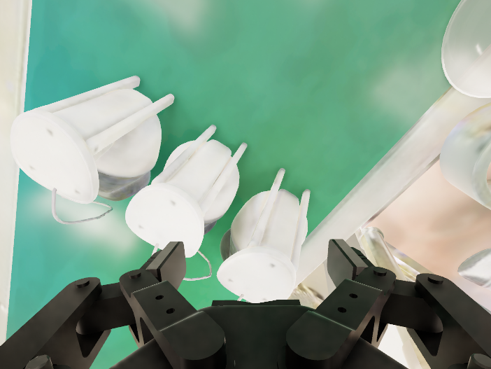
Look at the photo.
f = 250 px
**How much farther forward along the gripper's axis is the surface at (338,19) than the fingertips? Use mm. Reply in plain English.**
Approximately 149 millimeters.

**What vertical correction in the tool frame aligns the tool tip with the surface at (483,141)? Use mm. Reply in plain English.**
Moving 66 millimeters up aligns it.

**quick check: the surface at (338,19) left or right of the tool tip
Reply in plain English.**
Easy: right.

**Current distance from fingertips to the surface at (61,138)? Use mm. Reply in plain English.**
Close to 166 millimeters.

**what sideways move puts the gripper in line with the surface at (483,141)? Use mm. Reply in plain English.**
That's 206 millimeters to the right.

